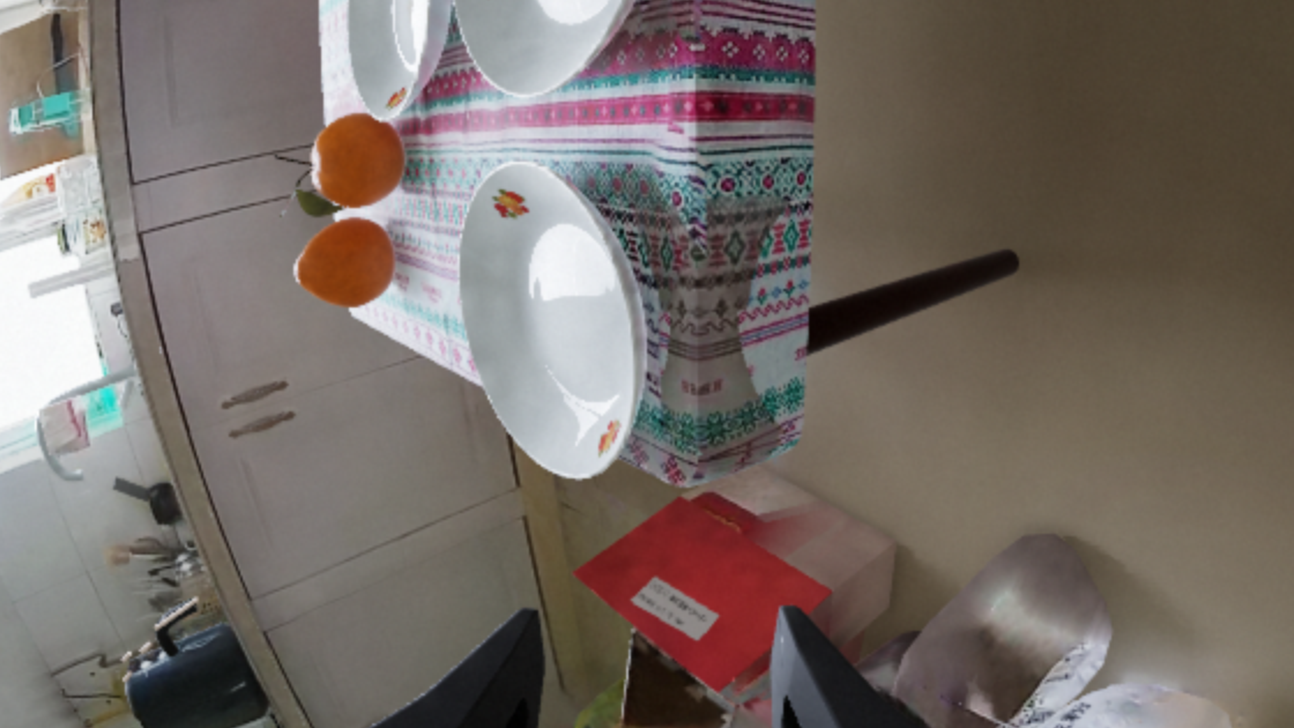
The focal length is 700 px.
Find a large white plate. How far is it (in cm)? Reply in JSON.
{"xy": [525, 317], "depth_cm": 43.1}
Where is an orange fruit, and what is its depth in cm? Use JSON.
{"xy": [368, 257], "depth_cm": 54.5}
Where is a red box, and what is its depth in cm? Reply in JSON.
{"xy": [814, 555], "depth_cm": 92.8}
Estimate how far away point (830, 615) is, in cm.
88.1
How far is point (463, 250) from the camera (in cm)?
41.3
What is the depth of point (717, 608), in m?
0.87
